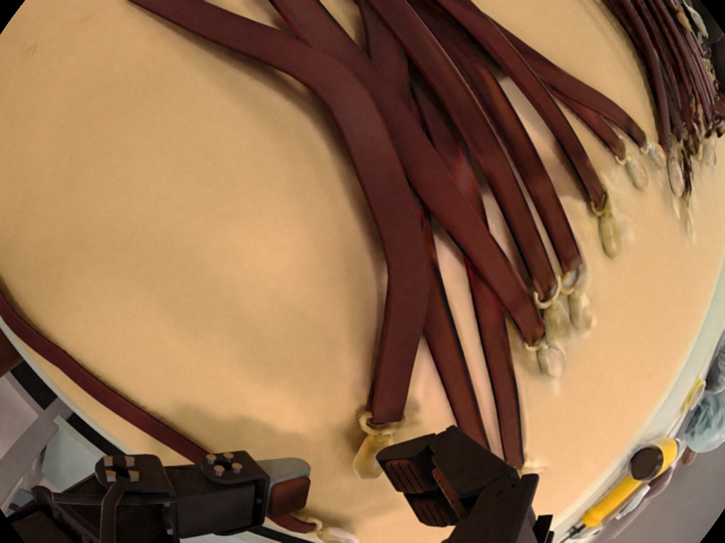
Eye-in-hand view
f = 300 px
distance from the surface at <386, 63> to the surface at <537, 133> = 9.0 cm
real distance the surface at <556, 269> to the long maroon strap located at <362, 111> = 13.8 cm
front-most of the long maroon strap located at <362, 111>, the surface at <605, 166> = the long maroon strap located at <362, 111>
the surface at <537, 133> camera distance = 12.9 cm
